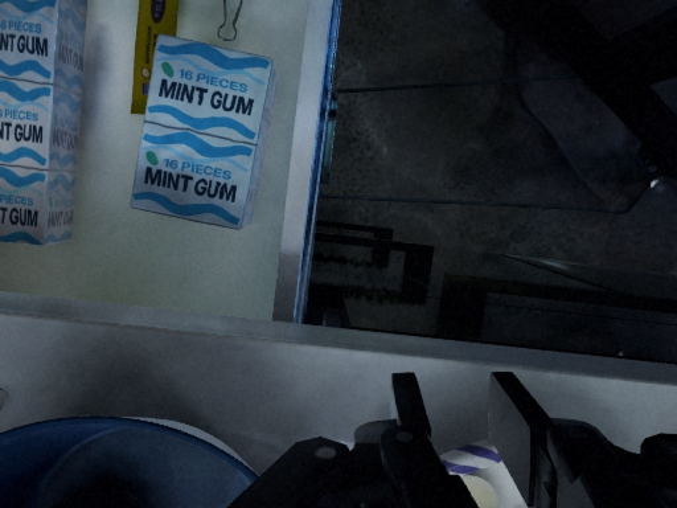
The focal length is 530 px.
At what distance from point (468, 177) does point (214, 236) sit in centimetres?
81.8

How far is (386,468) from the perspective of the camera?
0.11 meters

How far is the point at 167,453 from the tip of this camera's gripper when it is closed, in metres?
0.16

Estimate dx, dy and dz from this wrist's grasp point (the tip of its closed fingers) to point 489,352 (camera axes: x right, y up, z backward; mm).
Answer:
(46, -6, -119)

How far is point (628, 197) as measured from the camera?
3.733 feet

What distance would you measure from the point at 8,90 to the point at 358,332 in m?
0.27

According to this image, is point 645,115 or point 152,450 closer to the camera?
point 152,450

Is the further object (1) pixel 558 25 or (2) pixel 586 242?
(2) pixel 586 242

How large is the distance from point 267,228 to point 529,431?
297 millimetres

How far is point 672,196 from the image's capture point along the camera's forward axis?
44.94 inches

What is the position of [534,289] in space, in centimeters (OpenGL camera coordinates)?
(14.0, -2.5, -38.0)

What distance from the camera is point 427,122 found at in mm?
1102

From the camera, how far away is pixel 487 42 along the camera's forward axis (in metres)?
1.09

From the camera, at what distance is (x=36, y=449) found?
0.23 metres

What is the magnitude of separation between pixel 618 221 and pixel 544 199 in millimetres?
171

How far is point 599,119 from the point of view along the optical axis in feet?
3.66

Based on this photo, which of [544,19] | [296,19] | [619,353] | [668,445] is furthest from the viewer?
[544,19]

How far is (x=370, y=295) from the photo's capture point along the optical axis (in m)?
0.43

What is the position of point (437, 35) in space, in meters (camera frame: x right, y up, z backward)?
(0.200, 0.445, -1.083)

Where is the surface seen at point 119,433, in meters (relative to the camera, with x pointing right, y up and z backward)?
(-0.106, -0.087, -0.258)

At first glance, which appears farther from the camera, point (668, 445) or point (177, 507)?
point (177, 507)

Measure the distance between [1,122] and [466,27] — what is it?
3.142 ft

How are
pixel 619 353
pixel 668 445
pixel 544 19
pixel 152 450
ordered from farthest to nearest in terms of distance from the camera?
pixel 544 19, pixel 619 353, pixel 152 450, pixel 668 445

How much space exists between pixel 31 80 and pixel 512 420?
0.35 metres

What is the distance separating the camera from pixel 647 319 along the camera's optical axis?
1.578 feet

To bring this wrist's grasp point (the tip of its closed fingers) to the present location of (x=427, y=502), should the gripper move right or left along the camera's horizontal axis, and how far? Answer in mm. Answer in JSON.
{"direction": "left", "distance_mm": 20}

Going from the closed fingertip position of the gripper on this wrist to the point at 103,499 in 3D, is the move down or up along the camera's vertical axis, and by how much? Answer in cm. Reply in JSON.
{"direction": "down", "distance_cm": 6.4}
